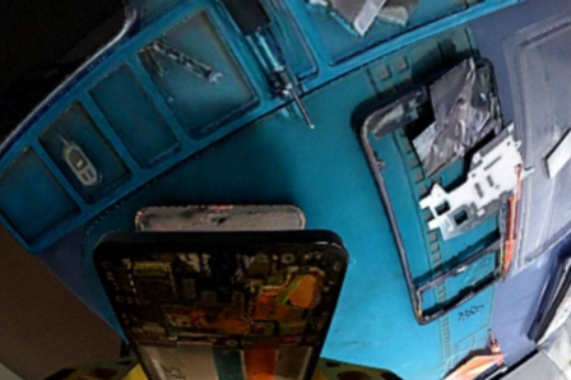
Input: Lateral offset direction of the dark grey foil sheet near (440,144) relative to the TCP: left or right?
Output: right
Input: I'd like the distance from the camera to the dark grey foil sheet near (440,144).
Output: 107 millimetres
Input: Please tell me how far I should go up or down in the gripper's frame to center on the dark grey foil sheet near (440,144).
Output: up: 99 millimetres
